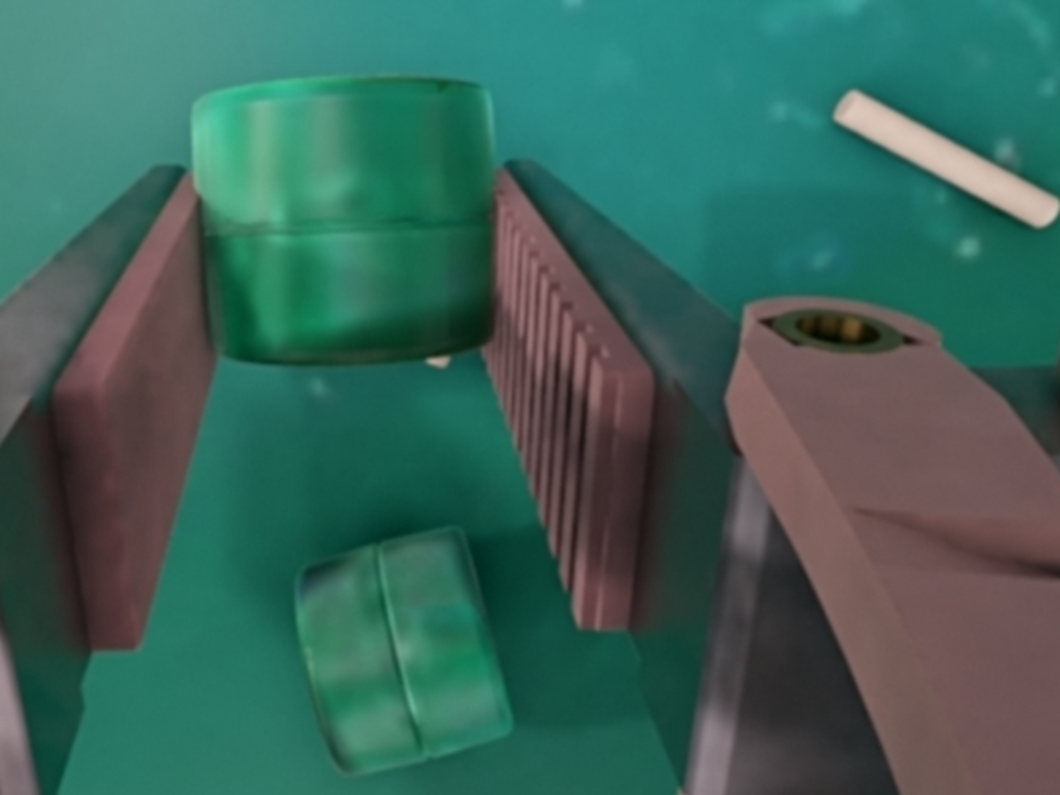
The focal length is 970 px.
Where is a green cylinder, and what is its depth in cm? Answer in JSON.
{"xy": [398, 215], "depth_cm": 9.0}
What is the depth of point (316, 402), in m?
0.159
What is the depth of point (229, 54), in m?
0.151
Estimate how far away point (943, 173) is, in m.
0.153
